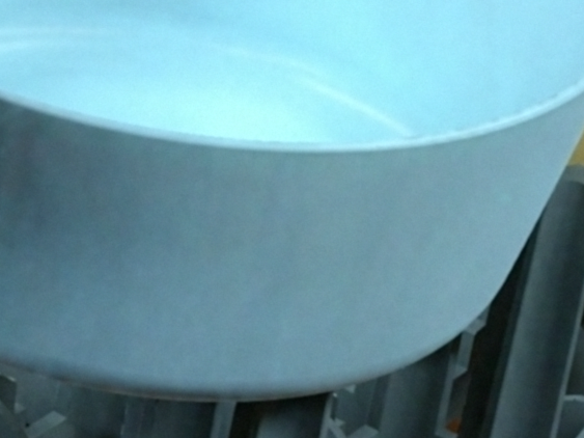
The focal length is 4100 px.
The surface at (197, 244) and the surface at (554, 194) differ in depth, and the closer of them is the surface at (197, 244).
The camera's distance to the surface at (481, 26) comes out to 581 mm.
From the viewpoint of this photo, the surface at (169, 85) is 597 mm away.
